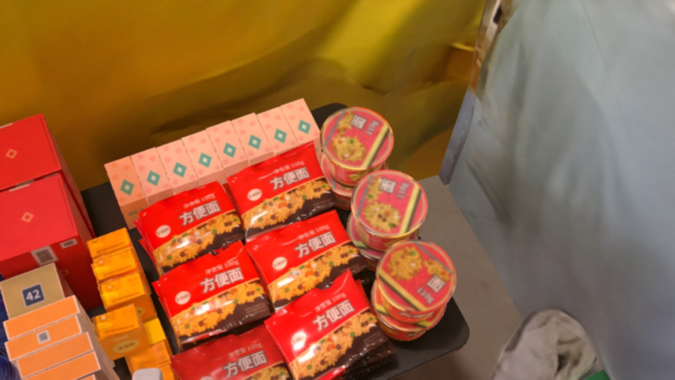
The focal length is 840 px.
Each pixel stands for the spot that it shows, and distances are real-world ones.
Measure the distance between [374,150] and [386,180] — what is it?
0.066 metres

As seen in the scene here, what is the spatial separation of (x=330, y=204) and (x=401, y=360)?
1.056 feet

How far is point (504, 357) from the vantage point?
7.455ft

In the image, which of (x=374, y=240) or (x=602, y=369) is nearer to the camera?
(x=374, y=240)

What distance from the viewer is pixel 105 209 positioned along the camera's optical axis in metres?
1.692

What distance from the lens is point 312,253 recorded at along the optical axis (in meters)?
1.503

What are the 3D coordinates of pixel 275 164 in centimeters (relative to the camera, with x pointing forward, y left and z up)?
(160.1, 11.9, 5.0)

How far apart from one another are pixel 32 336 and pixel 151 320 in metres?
0.248

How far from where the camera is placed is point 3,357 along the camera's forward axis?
1390mm

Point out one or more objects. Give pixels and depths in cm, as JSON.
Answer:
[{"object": "noodle tub", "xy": [403, 278], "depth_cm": 142.6}, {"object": "noodle packet", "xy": [310, 340], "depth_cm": 142.9}]

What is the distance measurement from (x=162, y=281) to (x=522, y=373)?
1.131 m

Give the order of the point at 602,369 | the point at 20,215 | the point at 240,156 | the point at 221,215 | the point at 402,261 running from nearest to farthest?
the point at 20,215, the point at 402,261, the point at 221,215, the point at 240,156, the point at 602,369

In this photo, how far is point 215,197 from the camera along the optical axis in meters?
1.554

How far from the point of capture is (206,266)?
1488mm

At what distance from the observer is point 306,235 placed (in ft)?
4.990

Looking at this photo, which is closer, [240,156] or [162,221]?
[162,221]

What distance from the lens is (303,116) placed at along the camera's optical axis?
1.699 meters

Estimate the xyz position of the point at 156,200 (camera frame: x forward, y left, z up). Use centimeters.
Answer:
(162.5, 35.1, -2.1)
